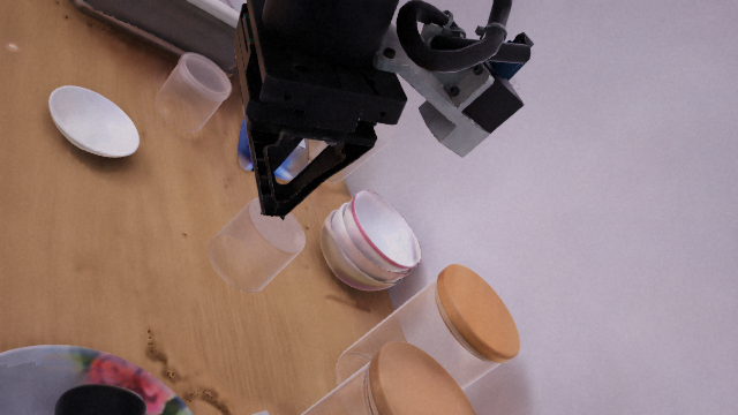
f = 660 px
**Find the real distance, not the image one, between the small clear plastic cup @ x=258, y=242 and the small white dish @ x=119, y=137. (in inches) Use a full sentence.**
The small white dish @ x=119, y=137 lies at a distance from the small clear plastic cup @ x=258, y=242 of about 6.9 in.

**What's the depth to the small clear plastic cup @ x=258, y=242 (inches)? Use a full sentence.**
The distance from the camera to the small clear plastic cup @ x=258, y=242 comes out to 23.7 in.

**Say the depth of the spot at x=321, y=337. (in inches) Use a full sentence.**
The scene depth at the spot at x=321, y=337 is 26.6 in.

**Work out whether the spot at x=411, y=27 or the small white dish @ x=119, y=137 is the more distant one. Use a full sentence.**
Measured from the camera, the farther of the spot at x=411, y=27 and the small white dish @ x=119, y=137 is the small white dish @ x=119, y=137.

**How far away from the viewer does the spot at x=13, y=224 sit (inches)? Use a full sentence.**
In camera coordinates, the spot at x=13, y=224 has a depth of 19.5 in.

